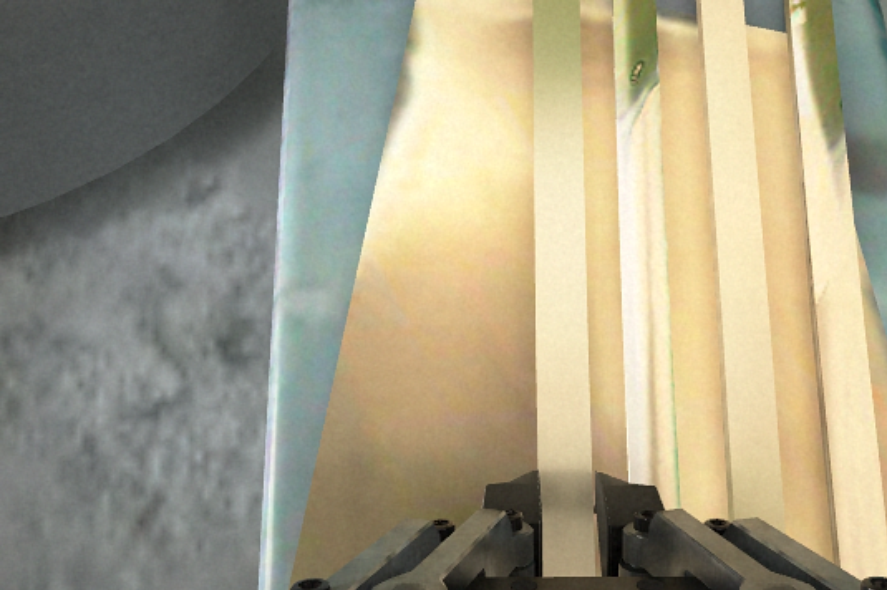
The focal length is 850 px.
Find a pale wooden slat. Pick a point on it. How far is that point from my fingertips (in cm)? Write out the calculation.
Where the fingertips would meet: at (565, 479), depth: about 23.2 cm
Pale wooden slat: at (556, 70), depth: about 25.7 cm
Ahead = object depth - fingertip depth = 25.7 - 23.2 = 2.5 cm
Right of the fingertips: about -0.2 cm
Down from the fingertips: about -11.9 cm
Distance = sqrt(ahead^2 + right^2 + down^2) = sqrt(2.5^2 + (-0.2)^2 + (-11.9)^2) = 12.2 cm
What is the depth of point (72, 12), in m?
0.297
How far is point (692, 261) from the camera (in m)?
0.273
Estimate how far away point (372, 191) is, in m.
0.282
